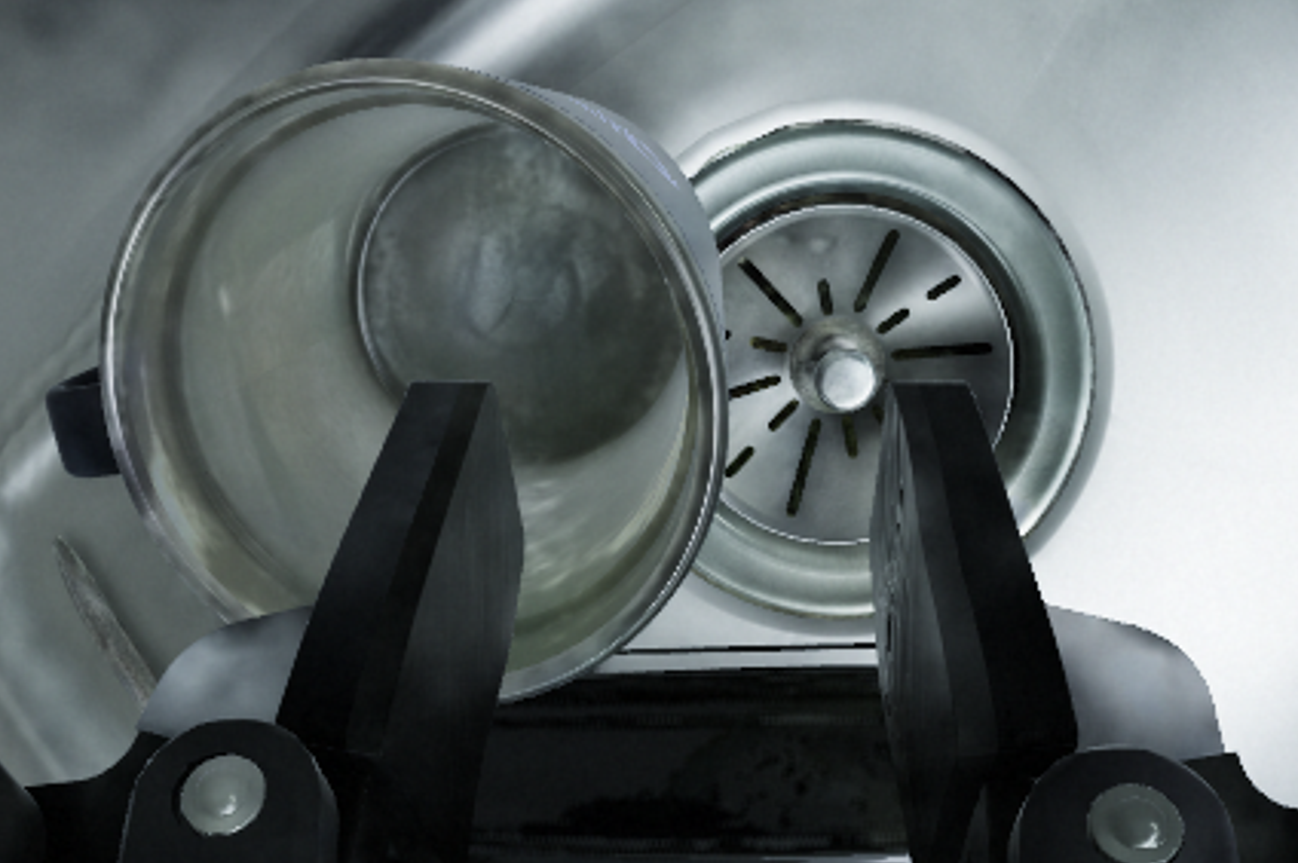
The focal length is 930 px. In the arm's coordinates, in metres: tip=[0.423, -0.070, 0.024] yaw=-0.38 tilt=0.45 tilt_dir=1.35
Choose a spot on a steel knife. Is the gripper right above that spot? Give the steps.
Steel knife: at (78, 573)
Going straight down, the gripper lands at: (722, 402)
Offset right in the picture ≈ -0.202 m
Offset up in the picture ≈ -0.079 m
Picture right, in the arm's axes = (cos(yaw), sin(yaw)) = (cos(-0.38), sin(-0.38)) = (0.929, -0.371)
Picture up, in the arm's axes = (-sin(yaw), cos(yaw)) = (0.371, 0.929)
Move = offset right × picture right + offset up × picture up = -0.202 × (0.929, -0.371) + (-0.079) × (0.371, 0.929) = (-0.217, 0.002) m
New position = tip + move = (0.423, -0.070) + (-0.217, 0.002) = (0.206, -0.068) m
Distance to move = √((-0.217)² + 0.002²) = 0.217 m
Lined up (within 0.02 m)? 0.217 ≥ 0.02, so no
